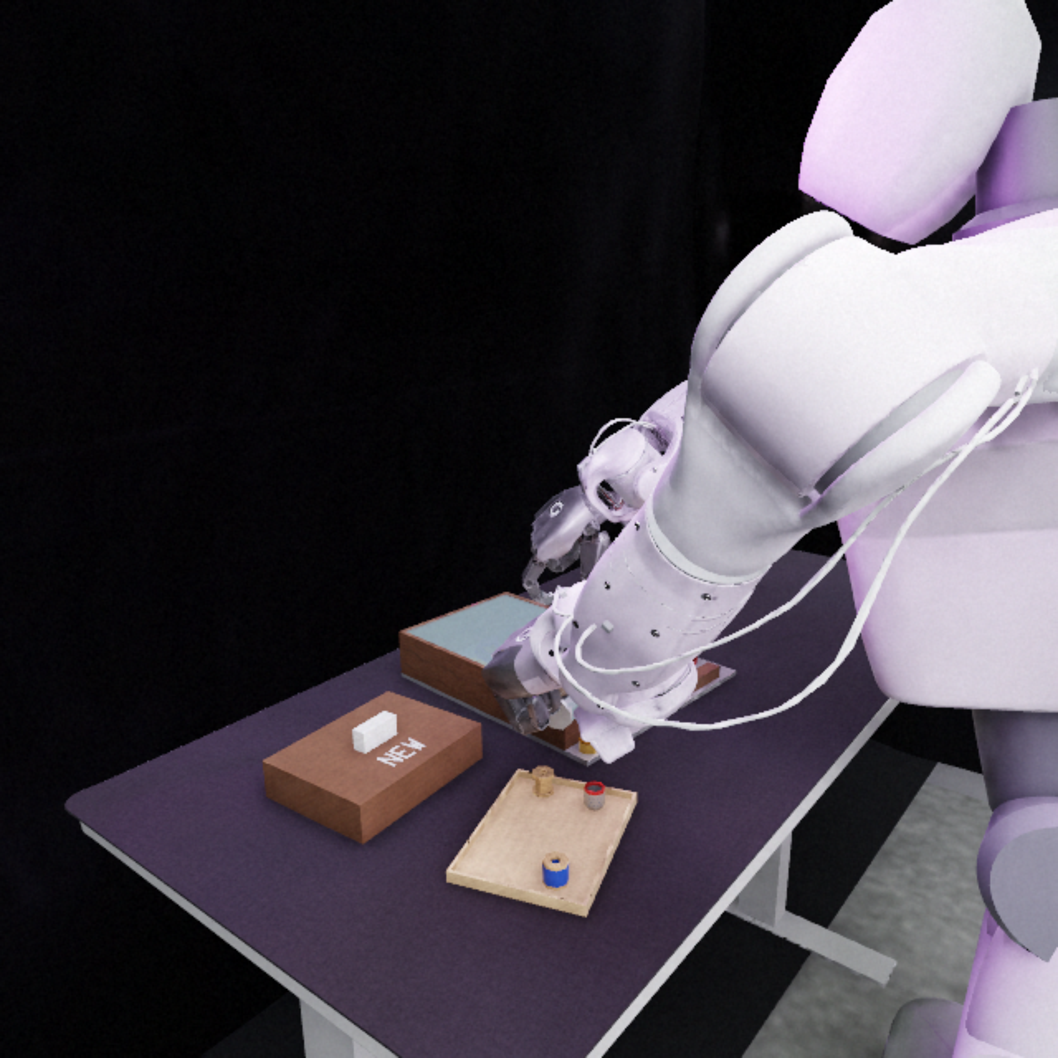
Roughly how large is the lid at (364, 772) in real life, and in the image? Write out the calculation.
Physical span ~ 19.3 cm
Opposite edges: (296, 811), (465, 717)
Span in the image = sqrt((465 - 296)**2 + (811 - 717)**2) = 193 px
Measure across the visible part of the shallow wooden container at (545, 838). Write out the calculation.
Physical span ~ 12.8 cm
Opposite edges: (481, 822), (613, 855)
Span in the image = sqrt((613 - 481)**2 + (855 - 822)**2) = 136 px
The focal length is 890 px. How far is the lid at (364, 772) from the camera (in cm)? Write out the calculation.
Distance from the camera = focal length * physical span / span in the image = 890 * 19.3 / 193 = 89.0 cm
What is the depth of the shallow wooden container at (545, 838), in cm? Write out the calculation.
Distance from the camera = focal length * physical span / span in the image = 890 * 12.8 / 136 = 83.8 cm
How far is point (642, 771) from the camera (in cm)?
91.5
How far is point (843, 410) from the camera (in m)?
0.370
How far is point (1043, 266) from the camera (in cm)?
53.0
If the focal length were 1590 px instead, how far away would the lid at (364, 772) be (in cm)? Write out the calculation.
Distance from the camera = focal length * physical span / span in the image = 1590 * 19.3 / 193 = 159.0 cm
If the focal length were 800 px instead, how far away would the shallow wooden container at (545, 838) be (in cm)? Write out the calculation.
Distance from the camera = focal length * physical span / span in the image = 800 * 12.8 / 136 = 75.3 cm
